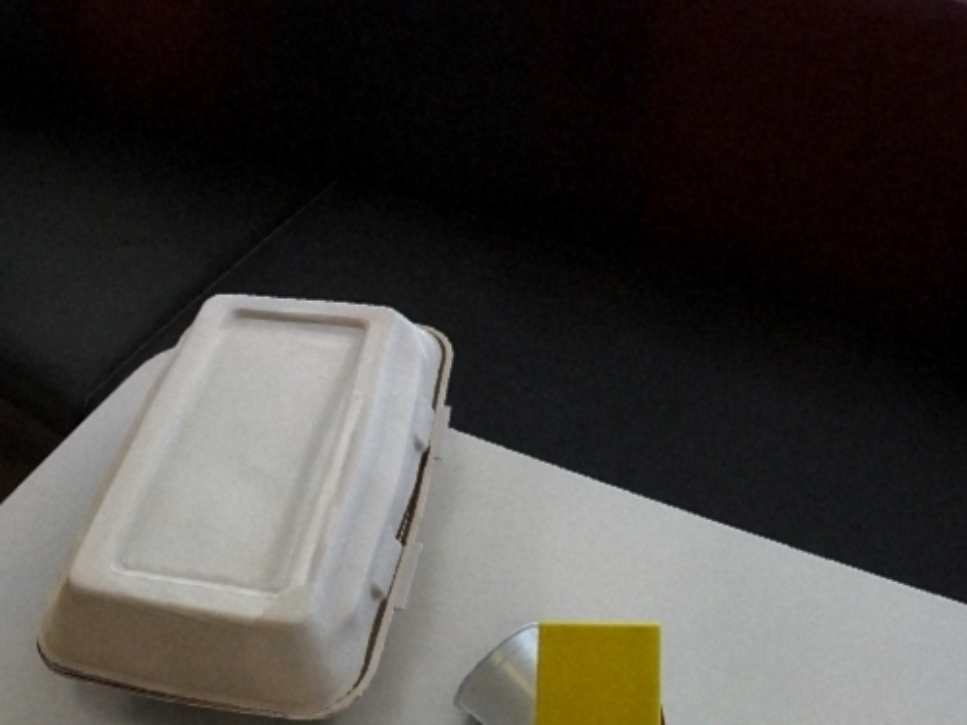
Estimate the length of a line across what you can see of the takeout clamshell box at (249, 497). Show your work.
Real size: about 14.1 cm
Opposite edges: (110, 466), (416, 536)
Size in the image = sqrt((416 - 110)^2 + (536 - 466)^2) = 314 px
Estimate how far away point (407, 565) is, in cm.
38.5
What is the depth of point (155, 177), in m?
1.239
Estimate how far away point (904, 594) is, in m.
0.413
